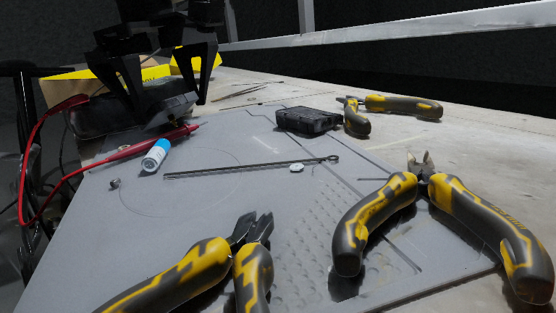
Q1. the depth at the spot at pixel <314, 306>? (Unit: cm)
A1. 14.2

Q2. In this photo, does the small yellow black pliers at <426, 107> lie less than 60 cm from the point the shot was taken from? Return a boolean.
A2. True

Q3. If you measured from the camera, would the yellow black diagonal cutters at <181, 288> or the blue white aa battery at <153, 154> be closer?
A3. yellow black diagonal cutters

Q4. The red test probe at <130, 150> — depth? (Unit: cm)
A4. 32.6

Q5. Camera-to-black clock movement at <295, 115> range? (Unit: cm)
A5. 34.4

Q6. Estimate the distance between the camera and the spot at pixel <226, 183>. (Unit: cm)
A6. 25.8

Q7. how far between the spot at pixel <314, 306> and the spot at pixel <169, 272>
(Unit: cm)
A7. 6.2

